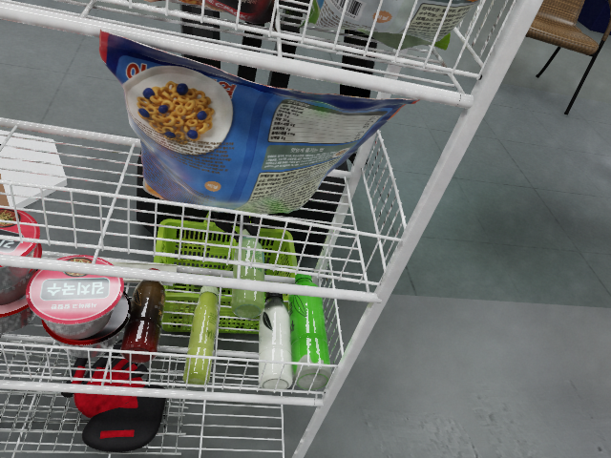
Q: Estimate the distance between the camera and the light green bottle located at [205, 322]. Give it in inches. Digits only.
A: 31.7
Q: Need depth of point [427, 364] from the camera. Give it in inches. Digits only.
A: 53.8
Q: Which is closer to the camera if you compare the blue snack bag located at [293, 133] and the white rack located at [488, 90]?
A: white rack
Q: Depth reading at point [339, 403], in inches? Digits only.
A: 47.9
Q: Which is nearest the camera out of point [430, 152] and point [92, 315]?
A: point [92, 315]
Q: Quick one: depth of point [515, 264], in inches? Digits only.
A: 70.4
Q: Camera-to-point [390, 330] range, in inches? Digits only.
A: 56.1
